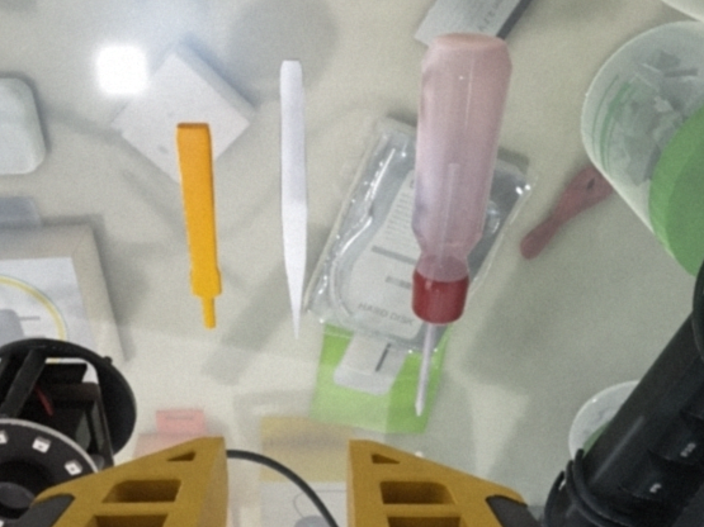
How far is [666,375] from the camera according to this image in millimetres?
238

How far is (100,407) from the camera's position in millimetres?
230

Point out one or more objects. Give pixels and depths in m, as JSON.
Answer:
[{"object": "tweezers", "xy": [292, 80], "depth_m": 0.195}, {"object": "pale pink screwdriver handle", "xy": [454, 60], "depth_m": 0.178}]

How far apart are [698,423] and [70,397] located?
0.671 ft

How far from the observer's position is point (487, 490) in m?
0.111

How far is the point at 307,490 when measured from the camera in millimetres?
274

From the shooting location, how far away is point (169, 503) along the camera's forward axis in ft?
0.337

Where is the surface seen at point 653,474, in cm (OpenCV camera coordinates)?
(10.1, 7.2, 24.8)

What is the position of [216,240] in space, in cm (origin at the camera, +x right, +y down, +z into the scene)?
(-4.2, -0.7, 21.8)

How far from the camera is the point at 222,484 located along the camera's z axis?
130 mm

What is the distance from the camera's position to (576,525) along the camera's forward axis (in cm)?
26.6

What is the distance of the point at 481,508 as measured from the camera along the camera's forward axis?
10.4 centimetres
